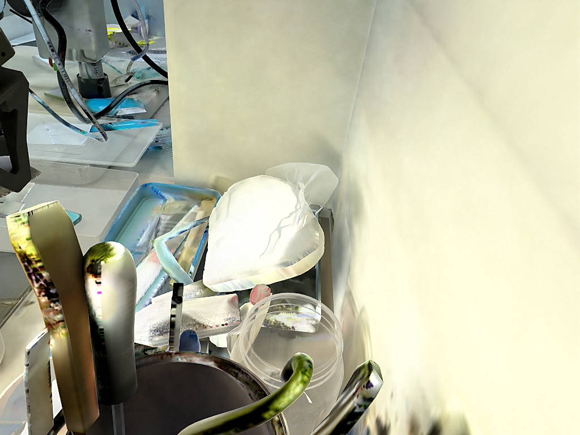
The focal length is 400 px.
The black cable @ column 71, row 88 is at a depth of 33 centimeters.
The shiny dark rod @ column 367, row 390 is at a depth of 10 centimeters.
The point at column 235, row 243 is at a depth of 28 centimeters.
The point at column 71, row 286 is at a depth of 12 centimeters.
The bright blue strip @ column 125, row 123 is at a depth of 47 centimeters.
The point at column 201, row 341 is at a depth of 25 centimeters.
As far as I can tell, the point at column 163, row 254 is 30 centimeters from the camera.
The z-distance from the camera to the point at column 137, row 428 is 18 centimeters.
